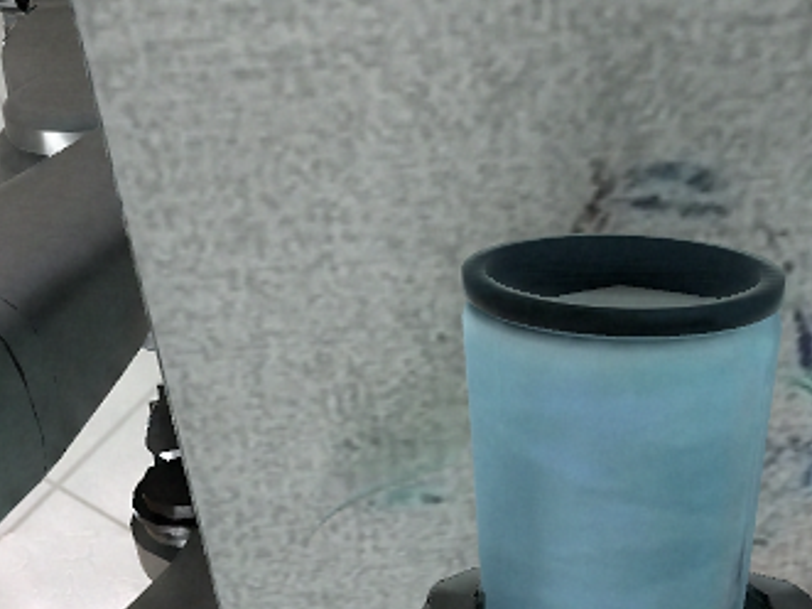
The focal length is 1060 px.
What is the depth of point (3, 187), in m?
0.460
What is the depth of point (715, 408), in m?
0.150
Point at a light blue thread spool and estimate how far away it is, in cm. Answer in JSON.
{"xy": [585, 536], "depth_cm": 15.4}
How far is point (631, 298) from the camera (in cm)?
16.1
